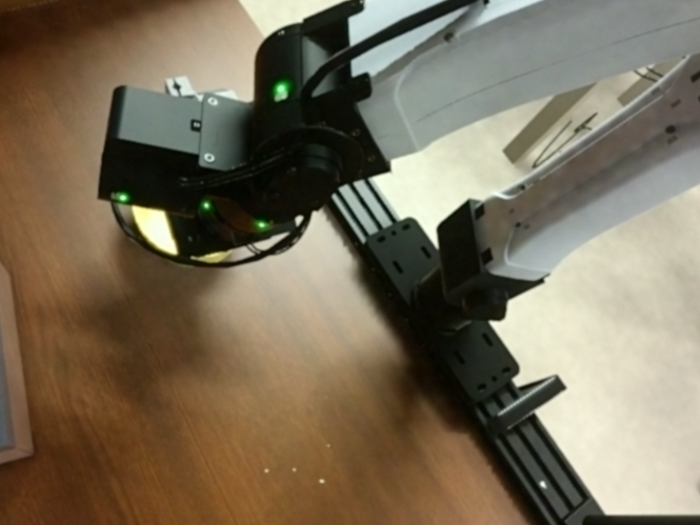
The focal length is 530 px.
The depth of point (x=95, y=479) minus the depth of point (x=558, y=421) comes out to -1037 mm.
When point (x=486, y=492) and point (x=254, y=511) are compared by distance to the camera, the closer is point (x=254, y=511).
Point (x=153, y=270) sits 511 mm from the camera.
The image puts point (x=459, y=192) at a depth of 1679 mm.
